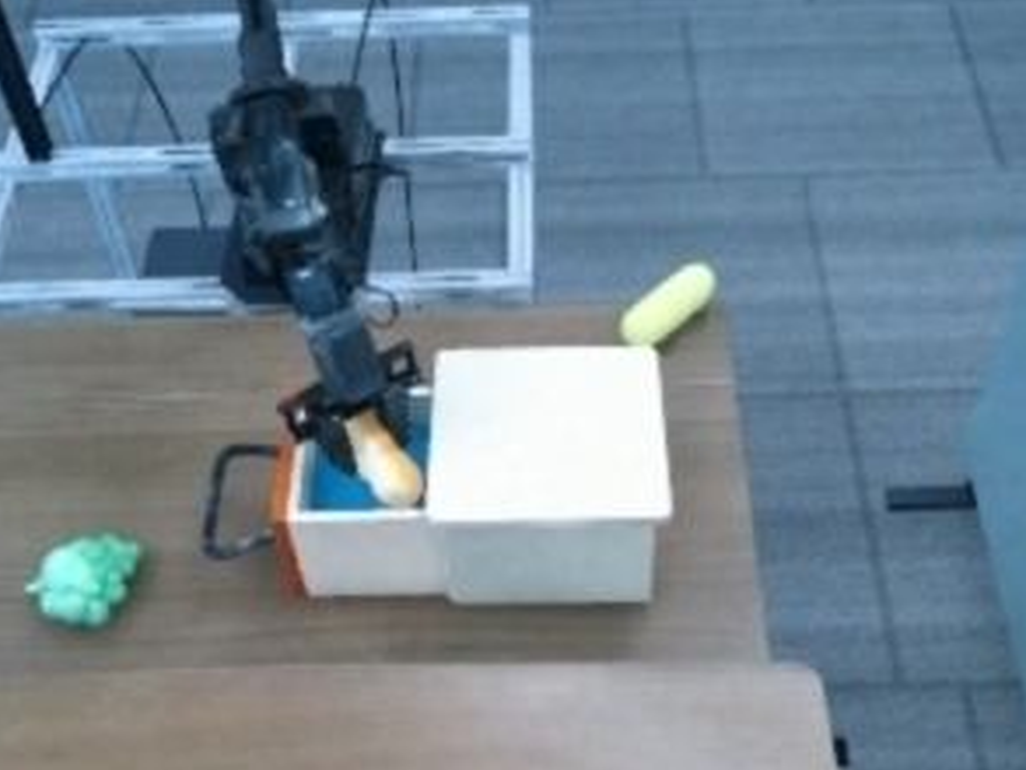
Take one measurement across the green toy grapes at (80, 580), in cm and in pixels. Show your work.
Real size ≈ 6.0 cm
Edge pixels: (65, 619), (98, 539)
Size in the image = √((98 − 65)² + (619 − 539)²) = 87 px
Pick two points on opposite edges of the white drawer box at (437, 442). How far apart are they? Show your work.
Real size ≈ 16.7 cm
Edge pixels: (437, 353), (437, 595)
Size in the image = 595 − 353 = 242 px
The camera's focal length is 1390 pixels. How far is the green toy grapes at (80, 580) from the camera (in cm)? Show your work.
Depth = focal length × real size / size in the image = 1390 × 6.0 / 87 = 95.9 cm
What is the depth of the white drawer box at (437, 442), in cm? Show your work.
Depth = focal length × real size / size in the image = 1390 × 16.7 / 242 = 95.9 cm
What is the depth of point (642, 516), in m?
0.871
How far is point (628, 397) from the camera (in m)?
0.932
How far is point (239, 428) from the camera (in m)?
1.069
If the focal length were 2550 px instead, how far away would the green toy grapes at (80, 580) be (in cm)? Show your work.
Depth = focal length × real size / size in the image = 2550 × 6.0 / 87 = 175.9 cm
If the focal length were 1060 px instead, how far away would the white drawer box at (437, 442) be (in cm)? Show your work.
Depth = focal length × real size / size in the image = 1060 × 16.7 / 242 = 73.1 cm
